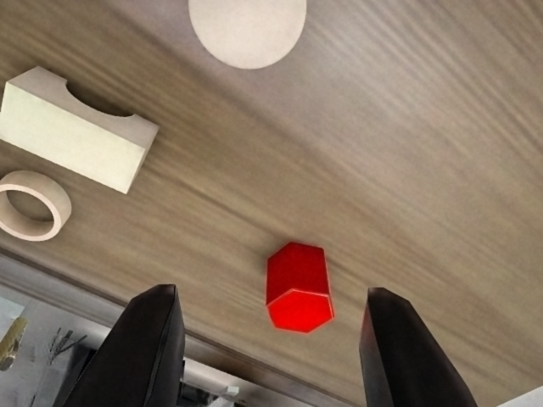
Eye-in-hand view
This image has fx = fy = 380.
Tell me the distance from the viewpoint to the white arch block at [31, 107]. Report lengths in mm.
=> I'd estimate 166 mm.
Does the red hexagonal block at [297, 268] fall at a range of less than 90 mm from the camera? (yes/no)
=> no
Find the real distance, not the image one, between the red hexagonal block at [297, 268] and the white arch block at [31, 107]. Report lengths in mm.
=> It's about 155 mm.
